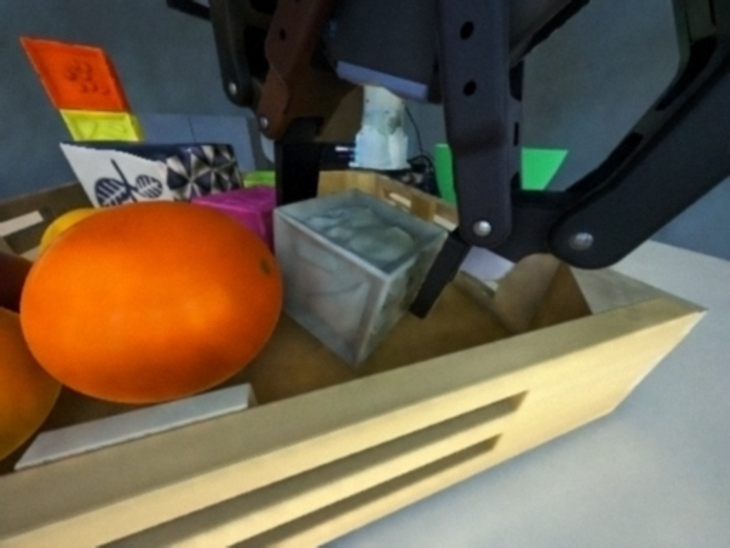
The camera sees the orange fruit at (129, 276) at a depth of 6.0 cm.
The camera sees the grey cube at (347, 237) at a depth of 9.4 cm.
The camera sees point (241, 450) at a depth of 3.5 cm.
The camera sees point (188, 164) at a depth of 16.3 cm.
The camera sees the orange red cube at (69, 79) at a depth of 23.9 cm.
